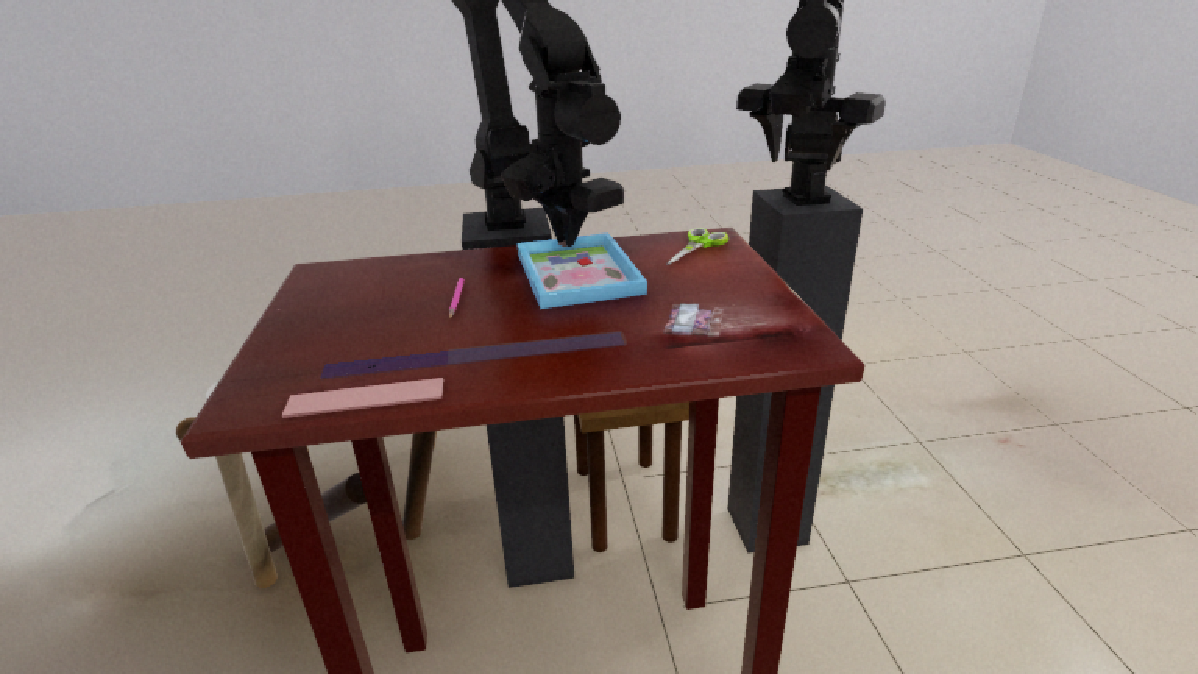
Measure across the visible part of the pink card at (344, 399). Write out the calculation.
Physical size ≈ 15.0 cm
Opposite edges: (285, 406), (442, 388)
Size in the image = sqrt((442 - 285)^2 + (406 - 388)^2) = 158 px
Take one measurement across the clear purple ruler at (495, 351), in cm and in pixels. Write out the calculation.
Physical size ≈ 32.4 cm
Opposite edges: (322, 371), (625, 337)
Size in the image = sqrt((625 - 322)^2 + (371 - 337)^2) = 305 px
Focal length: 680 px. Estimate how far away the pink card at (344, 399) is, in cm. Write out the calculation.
Depth = focal length * physical size / size in the image = 680 * 15.0 / 158 = 64.6 cm
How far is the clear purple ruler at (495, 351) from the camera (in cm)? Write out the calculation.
Depth = focal length * physical size / size in the image = 680 * 32.4 / 305 = 72.2 cm
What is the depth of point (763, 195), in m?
1.212
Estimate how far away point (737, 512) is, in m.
1.537
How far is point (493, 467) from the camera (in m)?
1.272
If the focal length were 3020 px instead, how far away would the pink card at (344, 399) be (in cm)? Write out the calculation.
Depth = focal length * physical size / size in the image = 3020 * 15.0 / 158 = 286.7 cm
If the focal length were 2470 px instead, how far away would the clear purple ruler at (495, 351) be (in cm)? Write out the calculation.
Depth = focal length * physical size / size in the image = 2470 * 32.4 / 305 = 262.4 cm
